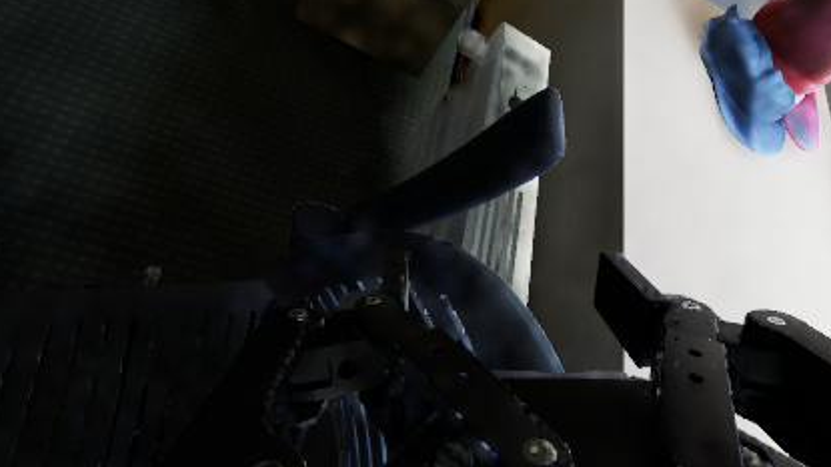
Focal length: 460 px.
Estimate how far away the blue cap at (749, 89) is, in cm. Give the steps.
Physical span ≈ 23.5 cm
Edges: (709, 18), (782, 148)
Span in the image = √((782 − 709)² + (148 − 18)²) = 149 px
Depth = focal length × physical span ÷ span in the image = 460 × 23.5 ÷ 149 = 72.6 cm
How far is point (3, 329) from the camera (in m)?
0.478
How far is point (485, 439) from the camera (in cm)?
7.0
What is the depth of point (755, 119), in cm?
69.2
